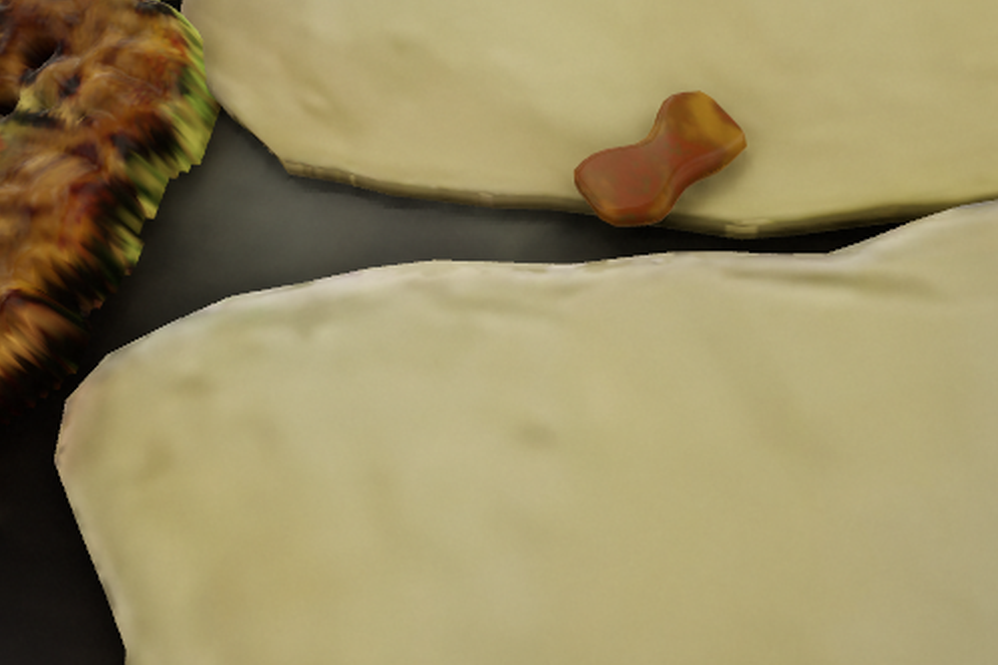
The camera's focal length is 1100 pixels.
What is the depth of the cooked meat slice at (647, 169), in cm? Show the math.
True size ≈ 3.2 cm
Edge pixels: (595, 212), (722, 108)
Size in the image = √((722 − 595)² + (212 − 108)²) = 164 px
Distance = focal length × true size / size in the image = 1100 × 3.2 / 164 = 21.5 cm
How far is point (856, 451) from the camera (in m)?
0.18
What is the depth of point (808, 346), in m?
0.19
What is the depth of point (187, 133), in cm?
23.6
